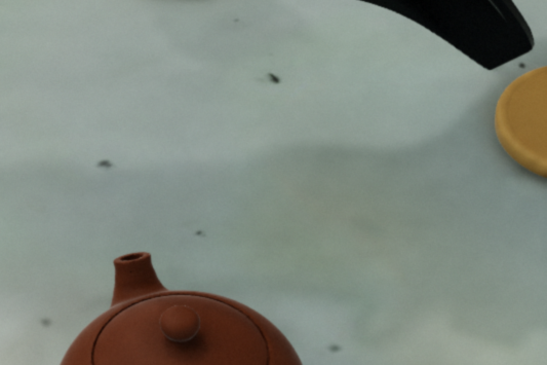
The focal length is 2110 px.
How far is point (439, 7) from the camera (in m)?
0.789
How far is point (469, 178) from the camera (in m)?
0.856
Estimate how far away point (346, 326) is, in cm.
79.9
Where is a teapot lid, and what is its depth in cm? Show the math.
Location: (189, 345)
Opposite edges: (94, 357), (266, 357)
Size in pixels = 266 - 94 = 172 px
Real size ≈ 5.7 cm
Depth = focal length * real size / size in pixels = 2110 * 5.7 / 172 = 69.9 cm
